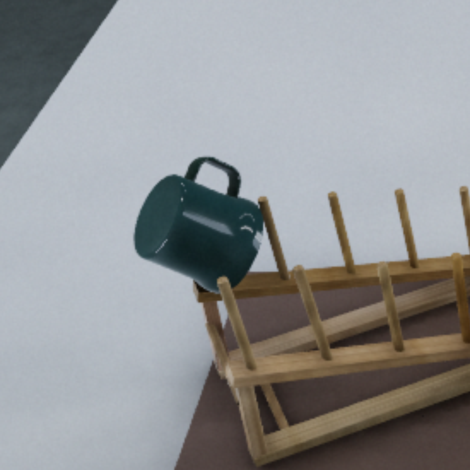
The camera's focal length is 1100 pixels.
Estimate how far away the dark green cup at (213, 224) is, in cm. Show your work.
True span ≈ 9.4 cm
Edge pixels: (148, 193), (259, 247)
Apparent span = sqrt((259 - 148)^2 + (247 - 193)^2) = 123 px
Depth = focal length * true span / apparent span = 1100 * 9.4 / 123 = 84.1 cm
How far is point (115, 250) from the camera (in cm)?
106.7
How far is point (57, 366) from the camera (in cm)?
94.0
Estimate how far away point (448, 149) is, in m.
1.150
